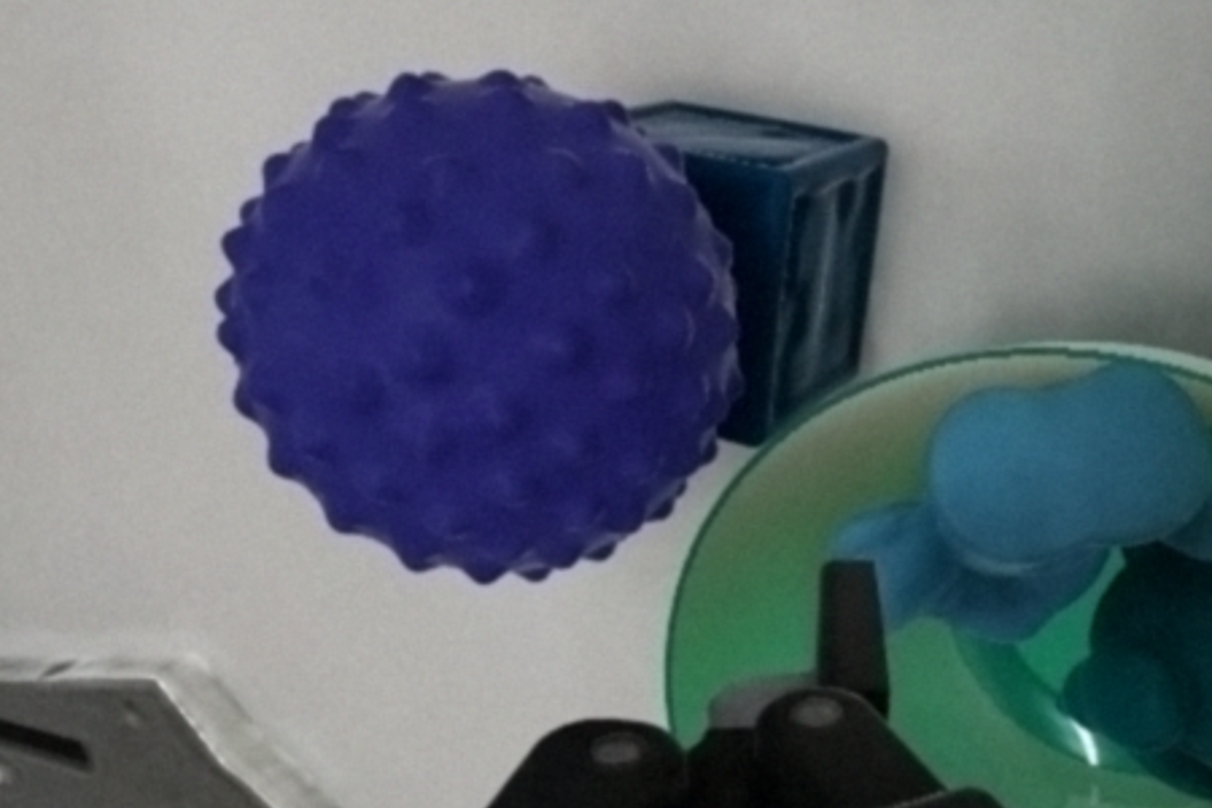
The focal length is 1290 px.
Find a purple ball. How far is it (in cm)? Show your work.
Location: (443, 364)
Edges: (218, 339), (734, 312)
Span in the image = √((734 − 218)² + (339 − 312)²) = 517 px
Actual span ≈ 7.9 cm
Depth = focal length × actual span ÷ span in the image = 1290 × 7.9 ÷ 517 = 19.7 cm
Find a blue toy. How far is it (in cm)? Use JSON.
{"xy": [981, 531], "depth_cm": 20.1}
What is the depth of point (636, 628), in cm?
35.6
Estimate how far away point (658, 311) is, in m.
0.19
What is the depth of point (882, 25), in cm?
26.7
